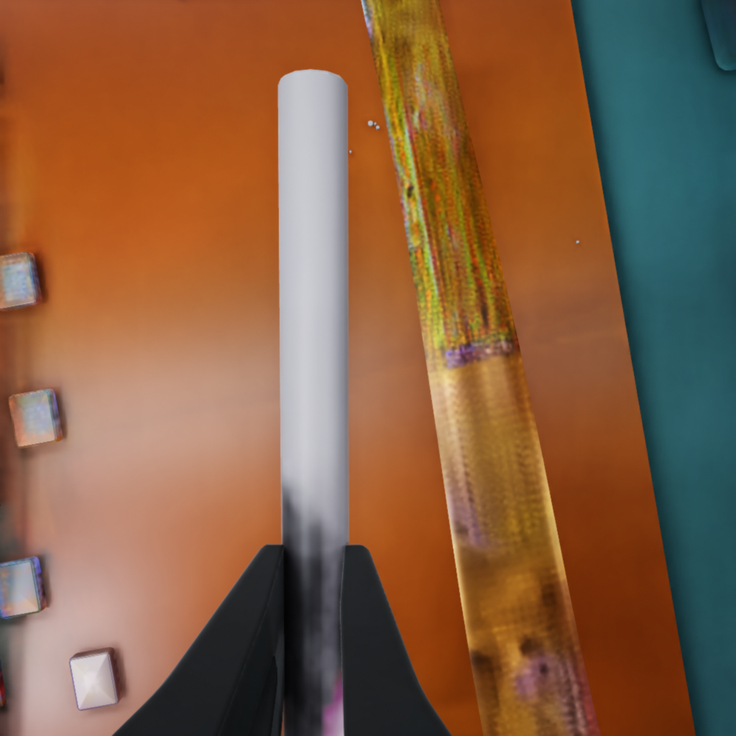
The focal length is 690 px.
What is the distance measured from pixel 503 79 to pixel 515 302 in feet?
0.163

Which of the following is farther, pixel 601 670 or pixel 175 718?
pixel 601 670

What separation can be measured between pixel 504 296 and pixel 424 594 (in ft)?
0.225

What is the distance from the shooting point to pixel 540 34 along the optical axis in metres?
0.153

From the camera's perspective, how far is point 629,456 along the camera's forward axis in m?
0.153

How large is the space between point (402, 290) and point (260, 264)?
0.105 ft

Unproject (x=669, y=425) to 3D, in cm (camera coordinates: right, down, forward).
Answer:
(7.1, 1.3, 16.2)

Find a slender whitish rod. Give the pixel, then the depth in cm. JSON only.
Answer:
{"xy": [324, 261], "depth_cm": 9.5}

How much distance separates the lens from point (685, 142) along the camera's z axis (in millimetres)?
162

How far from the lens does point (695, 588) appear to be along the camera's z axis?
161 mm

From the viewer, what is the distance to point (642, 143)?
162 millimetres

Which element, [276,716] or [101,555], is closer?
[276,716]

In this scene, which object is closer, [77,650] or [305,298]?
[305,298]

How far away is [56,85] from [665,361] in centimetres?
15.2

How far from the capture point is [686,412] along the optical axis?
6.36 inches

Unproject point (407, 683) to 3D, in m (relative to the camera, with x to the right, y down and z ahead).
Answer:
(0.004, 0.031, 0.068)

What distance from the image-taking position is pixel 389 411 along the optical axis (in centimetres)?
15.3

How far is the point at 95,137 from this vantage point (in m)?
0.153
